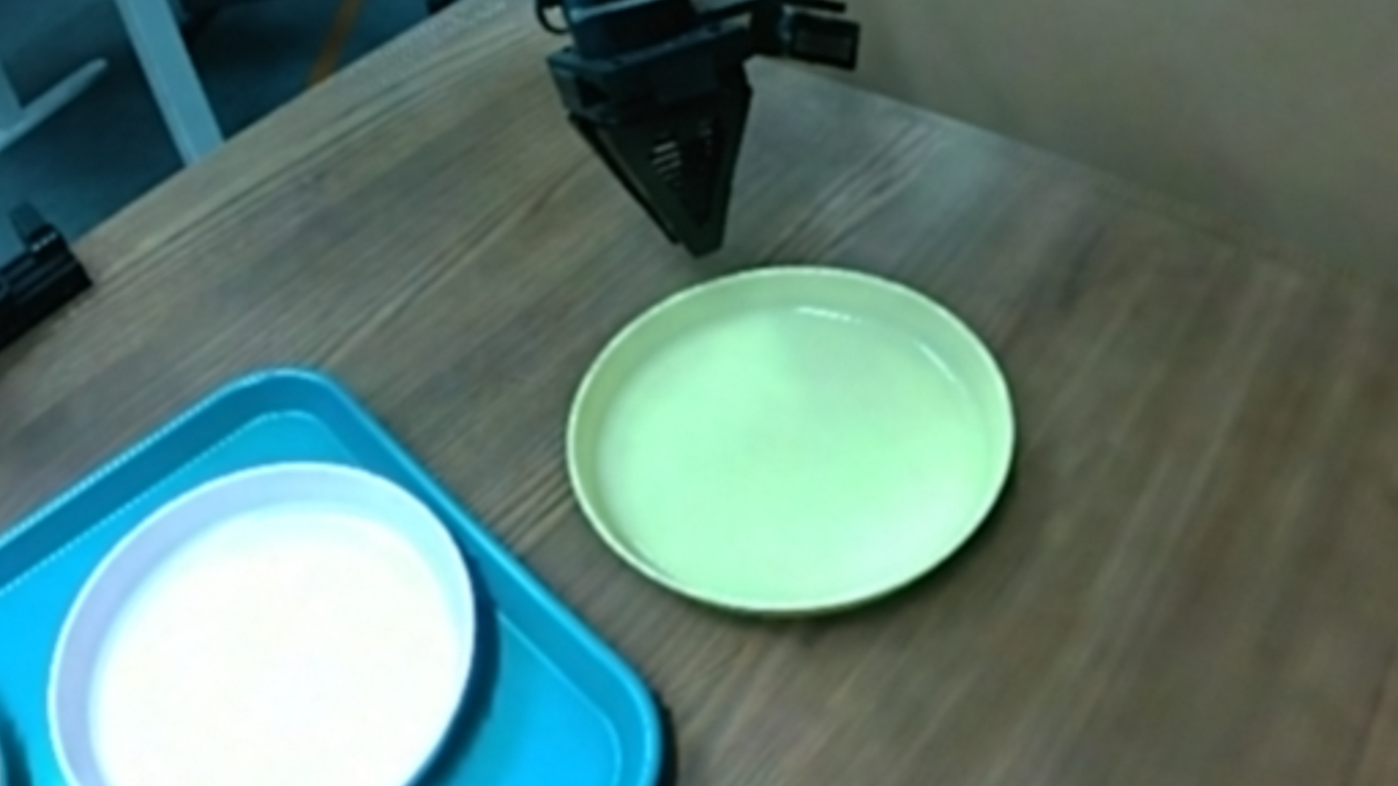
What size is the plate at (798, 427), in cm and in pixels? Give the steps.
True size ~ 18.5 cm
Opposite edges: (567, 442), (1013, 442)
Apparent size = 1013 - 567 = 446 px
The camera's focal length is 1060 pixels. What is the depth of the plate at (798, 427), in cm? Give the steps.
Depth = focal length * true size / apparent size = 1060 * 18.5 / 446 = 44.0 cm
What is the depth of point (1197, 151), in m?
0.508
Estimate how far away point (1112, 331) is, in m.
0.462
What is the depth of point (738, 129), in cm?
45.1
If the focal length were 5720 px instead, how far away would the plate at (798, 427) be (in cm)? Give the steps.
Depth = focal length * true size / apparent size = 5720 * 18.5 / 446 = 237.3 cm
